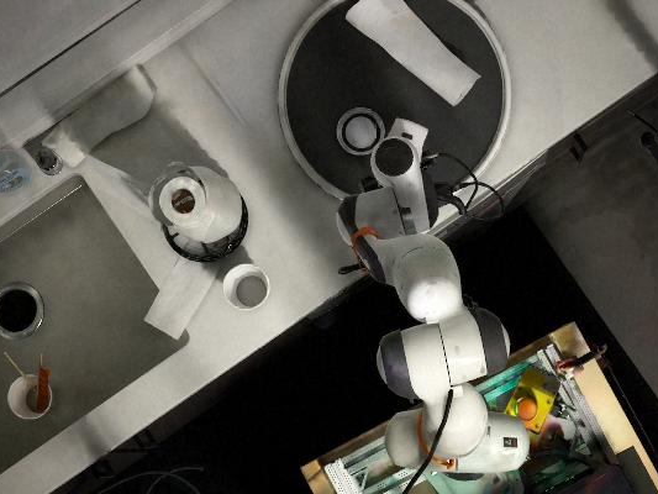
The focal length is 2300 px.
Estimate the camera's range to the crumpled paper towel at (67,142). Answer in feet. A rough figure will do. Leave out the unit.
15
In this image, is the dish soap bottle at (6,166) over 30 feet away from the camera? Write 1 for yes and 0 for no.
0
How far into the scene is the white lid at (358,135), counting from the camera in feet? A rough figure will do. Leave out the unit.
15
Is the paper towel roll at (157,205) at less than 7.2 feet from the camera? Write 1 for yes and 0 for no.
0
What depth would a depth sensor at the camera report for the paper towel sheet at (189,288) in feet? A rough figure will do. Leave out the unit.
15
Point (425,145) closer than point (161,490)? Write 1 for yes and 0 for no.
1
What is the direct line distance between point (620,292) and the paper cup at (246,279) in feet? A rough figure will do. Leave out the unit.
4
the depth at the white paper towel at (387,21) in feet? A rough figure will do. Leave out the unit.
15
